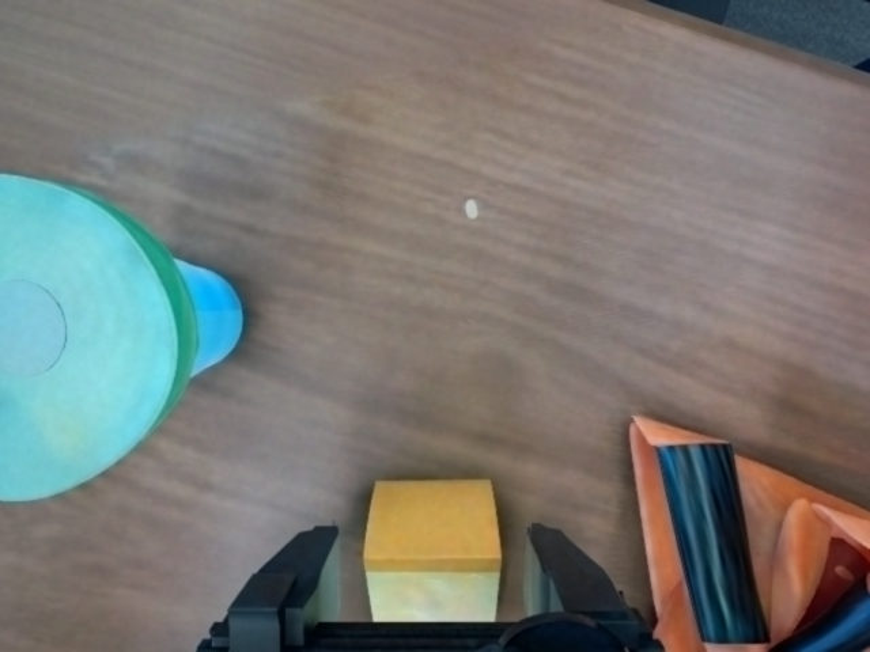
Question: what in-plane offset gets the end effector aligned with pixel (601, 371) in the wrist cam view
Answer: 0.054 metres to the right / 0.056 metres up.

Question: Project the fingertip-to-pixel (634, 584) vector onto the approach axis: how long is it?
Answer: 0.017 metres.

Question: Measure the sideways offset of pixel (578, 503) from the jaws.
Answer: 0.047 metres to the right.

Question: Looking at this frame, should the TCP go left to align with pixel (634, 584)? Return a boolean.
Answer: False

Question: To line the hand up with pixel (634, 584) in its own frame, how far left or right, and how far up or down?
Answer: 0.065 metres to the right / 0.014 metres down.

